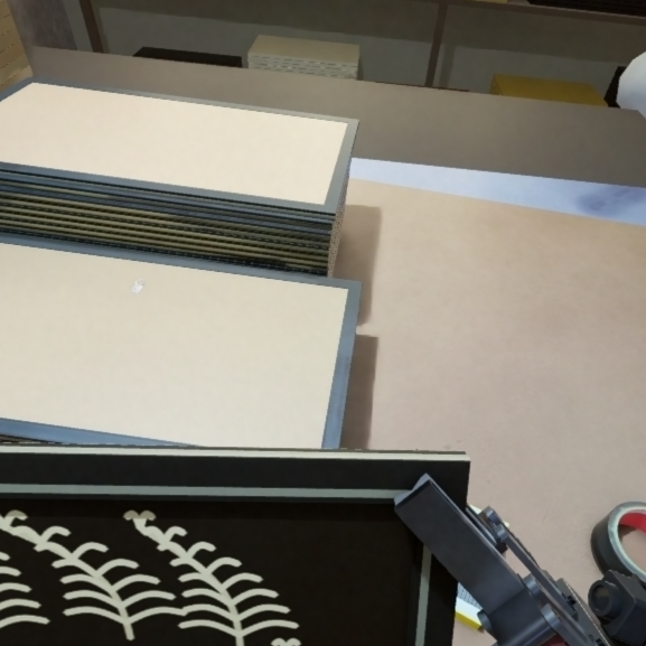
Operator: Who's closer to the camera, the surface at (x=336, y=458) or the surface at (x=249, y=281)?
Robot: The surface at (x=336, y=458).
Operator: Who's closer to the camera, the surface at (x=263, y=402) or the surface at (x=207, y=541)?
Robot: The surface at (x=207, y=541).
Operator: In the actual world, the surface at (x=263, y=402) is how far from the surface at (x=118, y=530)?
Robot: 11.9 inches.
Operator: The surface at (x=245, y=473) — depth?
Robot: 8.3 inches.
Operator: At what distance from the camera does the surface at (x=118, y=530) appear?
Robot: 8.7 inches.
Operator: what depth is the surface at (x=83, y=556) at
Robot: 8.8 inches.
Operator: how far apart the surface at (x=336, y=458) and the surface at (x=245, y=473)
Robot: 1.6 inches.
Operator: Any idea how far the surface at (x=83, y=556) is from the surface at (x=207, y=541)?
Robot: 2.3 inches.
